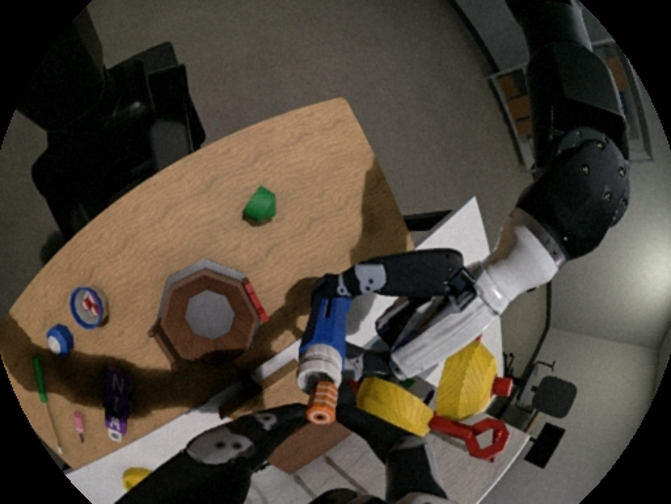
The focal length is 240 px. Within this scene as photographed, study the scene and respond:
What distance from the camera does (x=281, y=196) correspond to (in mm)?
286

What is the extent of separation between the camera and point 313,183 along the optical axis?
30.4cm

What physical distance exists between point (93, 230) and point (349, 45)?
1639 millimetres

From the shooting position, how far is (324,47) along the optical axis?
106.5 cm

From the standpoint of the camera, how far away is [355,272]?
16.6 centimetres

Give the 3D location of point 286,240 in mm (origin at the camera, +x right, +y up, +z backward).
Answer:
(-60, 14, -293)

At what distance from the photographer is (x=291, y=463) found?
25.5 cm

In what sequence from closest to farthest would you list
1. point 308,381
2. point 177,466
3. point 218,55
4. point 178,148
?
point 177,466 < point 308,381 < point 178,148 < point 218,55

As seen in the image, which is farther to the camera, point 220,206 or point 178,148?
point 178,148

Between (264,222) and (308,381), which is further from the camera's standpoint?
(264,222)

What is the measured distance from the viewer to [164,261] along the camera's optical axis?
8.96 inches

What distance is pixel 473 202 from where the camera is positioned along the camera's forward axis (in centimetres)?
47.1

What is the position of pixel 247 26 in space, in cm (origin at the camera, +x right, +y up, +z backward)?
(-48.7, 123.6, -85.3)

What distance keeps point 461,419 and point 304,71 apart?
144.6cm

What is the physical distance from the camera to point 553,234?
0.328 feet

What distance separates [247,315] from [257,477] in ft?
0.980

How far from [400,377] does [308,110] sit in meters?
0.328
